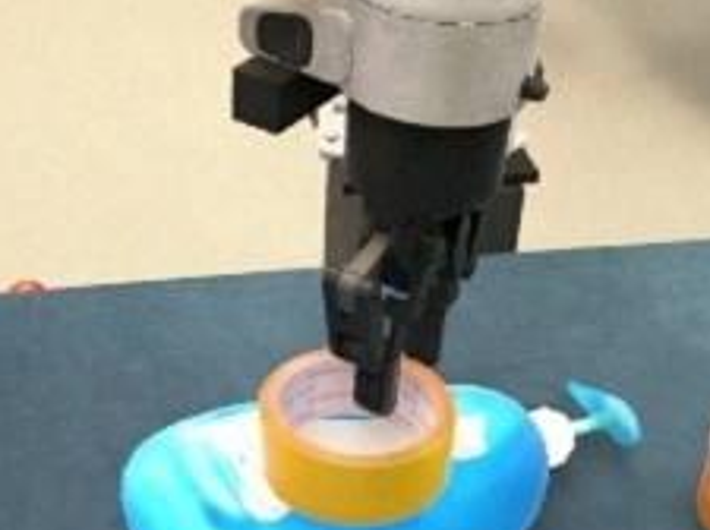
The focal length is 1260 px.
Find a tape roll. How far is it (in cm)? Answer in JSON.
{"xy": [351, 503], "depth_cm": 61.0}
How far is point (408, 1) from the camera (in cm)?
50.1
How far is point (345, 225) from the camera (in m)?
1.10
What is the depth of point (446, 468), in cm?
63.4
